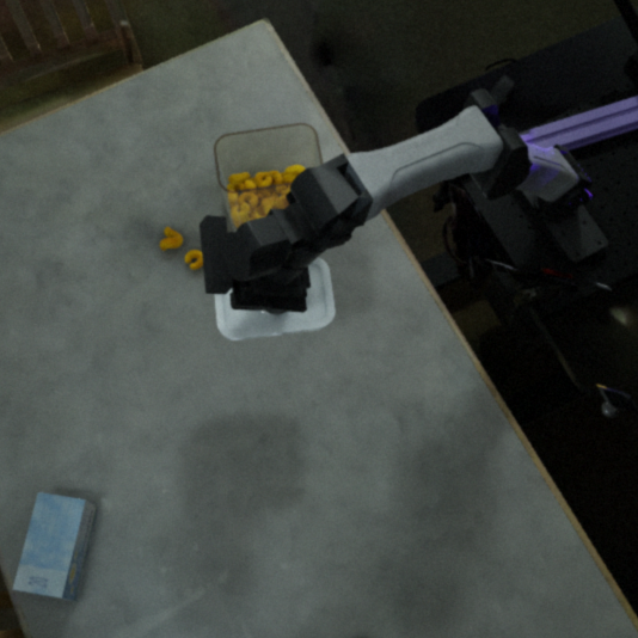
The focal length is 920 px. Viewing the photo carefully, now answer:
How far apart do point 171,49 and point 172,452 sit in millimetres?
1494

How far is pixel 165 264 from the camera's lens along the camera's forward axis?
145.8 cm

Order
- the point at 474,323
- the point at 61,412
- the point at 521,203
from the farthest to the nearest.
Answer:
the point at 474,323 > the point at 521,203 > the point at 61,412

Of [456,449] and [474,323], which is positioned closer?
[456,449]

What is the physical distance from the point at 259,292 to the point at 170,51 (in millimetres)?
1591

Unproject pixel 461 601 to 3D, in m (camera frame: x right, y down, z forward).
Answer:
(0.195, 0.386, 1.287)

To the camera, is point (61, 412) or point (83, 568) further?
point (61, 412)

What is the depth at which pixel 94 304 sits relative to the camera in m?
1.436

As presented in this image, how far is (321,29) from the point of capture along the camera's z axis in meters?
2.518

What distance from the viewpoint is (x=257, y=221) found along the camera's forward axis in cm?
100.1

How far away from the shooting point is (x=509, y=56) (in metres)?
2.482

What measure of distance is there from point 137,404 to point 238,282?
0.366 m

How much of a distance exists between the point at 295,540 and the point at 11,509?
41.3cm

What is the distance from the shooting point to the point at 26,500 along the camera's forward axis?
133.4 centimetres

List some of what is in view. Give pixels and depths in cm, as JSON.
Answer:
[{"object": "light blue tea box", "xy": [38, 565], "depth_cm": 122.6}]

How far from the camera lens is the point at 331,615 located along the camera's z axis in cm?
128.1

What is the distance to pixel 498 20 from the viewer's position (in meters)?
2.523

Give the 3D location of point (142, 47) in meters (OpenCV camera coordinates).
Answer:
(-0.491, -0.757, 2.501)
